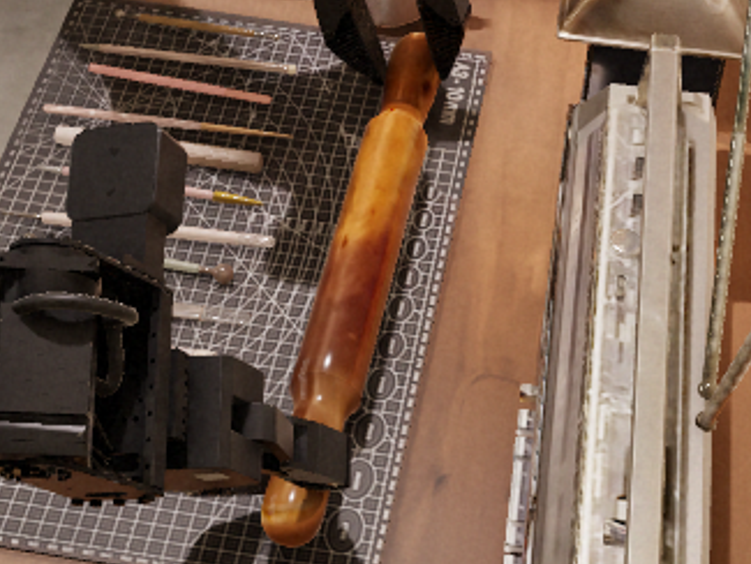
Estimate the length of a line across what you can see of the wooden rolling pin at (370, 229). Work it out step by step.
Actual size ≈ 4.2 cm
Edges: (337, 220), (403, 238)
Size in the image = √((403 − 337)² + (238 − 220)²) = 68 px
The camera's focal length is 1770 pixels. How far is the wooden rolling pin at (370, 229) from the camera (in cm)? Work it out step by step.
Distance = focal length × actual size / size in the image = 1770 × 4.2 / 68 = 109.3 cm
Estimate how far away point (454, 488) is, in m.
1.016
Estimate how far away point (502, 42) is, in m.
1.259
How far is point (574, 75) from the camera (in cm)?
124.1
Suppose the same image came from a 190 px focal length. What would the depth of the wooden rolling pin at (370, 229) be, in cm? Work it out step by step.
Distance = focal length × actual size / size in the image = 190 × 4.2 / 68 = 11.7 cm
